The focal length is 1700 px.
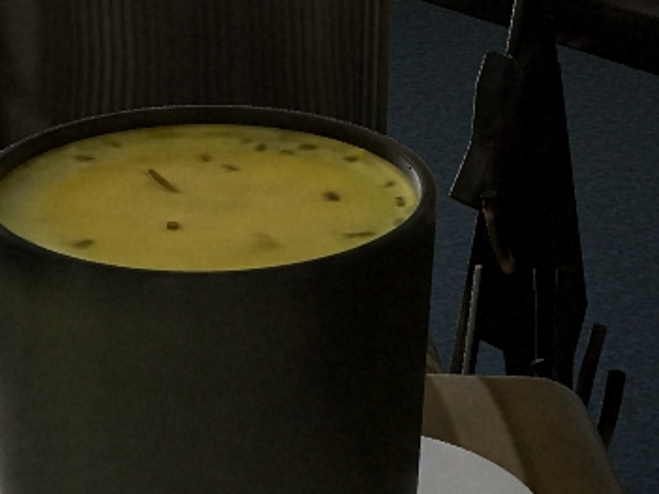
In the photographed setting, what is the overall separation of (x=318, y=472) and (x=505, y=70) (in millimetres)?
369

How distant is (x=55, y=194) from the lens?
33.3cm

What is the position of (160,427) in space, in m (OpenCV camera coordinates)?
(-0.029, 0.031, 0.297)

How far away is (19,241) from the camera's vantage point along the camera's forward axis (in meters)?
0.296

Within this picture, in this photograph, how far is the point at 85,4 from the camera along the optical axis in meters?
1.125

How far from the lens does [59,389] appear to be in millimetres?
301

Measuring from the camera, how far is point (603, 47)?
2.130ft

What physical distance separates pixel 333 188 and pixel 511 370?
44.3 cm

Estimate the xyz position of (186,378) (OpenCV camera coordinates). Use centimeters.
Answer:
(-2.5, 2.3, 29.2)

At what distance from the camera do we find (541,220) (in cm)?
71.0

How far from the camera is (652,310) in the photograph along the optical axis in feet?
6.833

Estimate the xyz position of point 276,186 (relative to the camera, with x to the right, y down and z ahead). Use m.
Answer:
(-0.011, -0.012, 0.340)

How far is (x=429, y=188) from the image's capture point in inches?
12.68

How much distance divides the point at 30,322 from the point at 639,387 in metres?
1.657

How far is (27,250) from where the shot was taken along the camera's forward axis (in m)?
0.294
